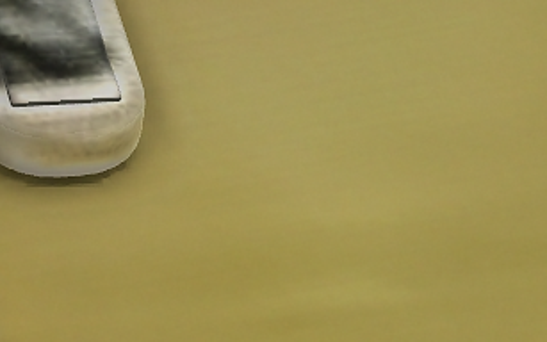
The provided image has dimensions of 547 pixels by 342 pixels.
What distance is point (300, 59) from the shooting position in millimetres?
475

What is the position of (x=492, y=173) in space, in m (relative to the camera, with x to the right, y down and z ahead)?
(0.030, 0.000, 0.462)

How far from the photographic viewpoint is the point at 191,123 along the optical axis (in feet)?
1.515

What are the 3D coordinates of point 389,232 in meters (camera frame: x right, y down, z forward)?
(0.015, 0.008, 0.450)

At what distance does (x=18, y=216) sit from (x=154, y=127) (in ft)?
0.089

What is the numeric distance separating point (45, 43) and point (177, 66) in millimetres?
23

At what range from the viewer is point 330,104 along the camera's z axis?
1.538ft

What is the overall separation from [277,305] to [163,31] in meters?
0.057

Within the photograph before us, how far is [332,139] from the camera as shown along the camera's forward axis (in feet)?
1.519

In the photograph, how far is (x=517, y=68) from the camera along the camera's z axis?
0.480 meters

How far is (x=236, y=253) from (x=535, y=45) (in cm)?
6.6

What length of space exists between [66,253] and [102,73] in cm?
2.8

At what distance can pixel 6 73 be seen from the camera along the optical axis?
1.477 ft

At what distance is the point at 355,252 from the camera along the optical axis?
0.446 m

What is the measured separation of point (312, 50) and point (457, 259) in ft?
0.148

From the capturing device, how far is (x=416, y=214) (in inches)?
17.85

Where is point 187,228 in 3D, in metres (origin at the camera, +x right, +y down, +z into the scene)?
(-0.011, 0.008, 0.445)

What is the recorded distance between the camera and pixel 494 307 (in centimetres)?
44.1
